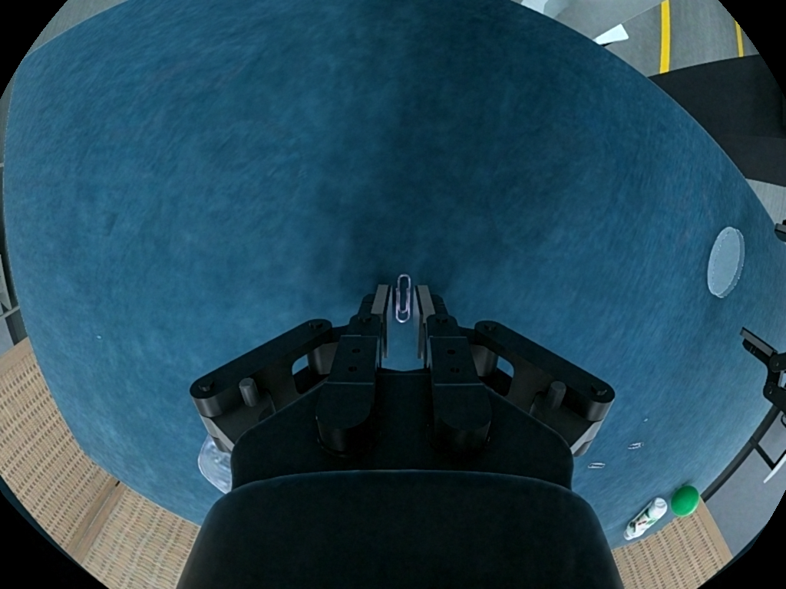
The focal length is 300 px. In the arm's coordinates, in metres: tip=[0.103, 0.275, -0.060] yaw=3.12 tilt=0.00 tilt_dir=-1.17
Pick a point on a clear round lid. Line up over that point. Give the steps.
Clear round lid: pixel (731, 242)
Where the gripper would land: (402, 297)
Gap right in the image ~ 0.285 m
Gap up in the image ~ 0.054 m
Image right, in the arm's axes = (cos(yaw), sin(yaw)) = (cos(3.12), sin(3.12)) = (-1.000, 0.022)
Image up, in the arm's axes = (-sin(yaw), cos(yaw)) = (-0.022, -1.000)
Move = gap right * image right + gap up * image up = 0.285 * (-1.000, 0.022) + 0.054 * (-0.022, -1.000) = (-0.286, -0.048) m
Goal = tip + move = (0.103, 0.275) + (-0.286, -0.048) = (-0.183, 0.227) m
Distance to move = sqrt((-0.286)**2 + (-0.048)**2) = 0.290 m
Lined up before the move (within 0.02 m)? 0.290 >= 0.02, so no
